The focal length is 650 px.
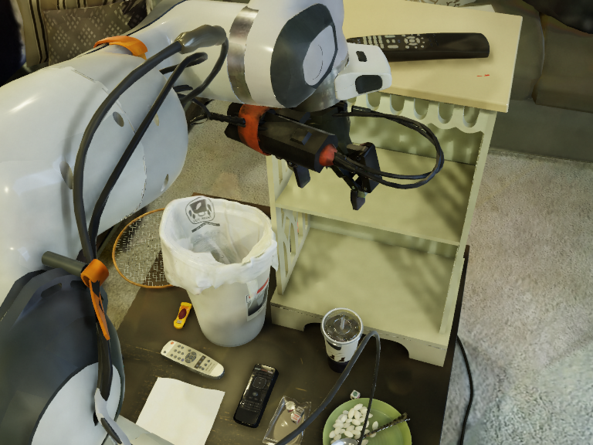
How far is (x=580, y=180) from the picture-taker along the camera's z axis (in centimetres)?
245.1

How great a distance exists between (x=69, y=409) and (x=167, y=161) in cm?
17.4

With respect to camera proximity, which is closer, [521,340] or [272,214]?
[272,214]

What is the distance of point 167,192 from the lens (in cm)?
246.3

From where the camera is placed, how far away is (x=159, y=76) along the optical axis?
1.454 ft

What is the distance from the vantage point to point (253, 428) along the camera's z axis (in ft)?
4.656

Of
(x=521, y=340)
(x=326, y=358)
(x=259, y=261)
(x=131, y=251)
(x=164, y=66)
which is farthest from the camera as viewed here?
(x=131, y=251)

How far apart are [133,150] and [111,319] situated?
1.791m

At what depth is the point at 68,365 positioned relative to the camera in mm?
326

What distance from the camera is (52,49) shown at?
2232 millimetres

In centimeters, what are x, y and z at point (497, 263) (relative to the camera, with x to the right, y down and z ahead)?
(67.4, 13.9, 219.6)

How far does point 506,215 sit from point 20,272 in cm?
218.9

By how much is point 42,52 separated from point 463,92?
183.6cm

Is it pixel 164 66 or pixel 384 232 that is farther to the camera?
pixel 384 232

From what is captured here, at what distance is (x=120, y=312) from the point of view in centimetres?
209.7

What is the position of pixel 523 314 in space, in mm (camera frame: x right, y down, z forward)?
(714, 290, 2055)

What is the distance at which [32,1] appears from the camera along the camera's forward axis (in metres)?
2.254
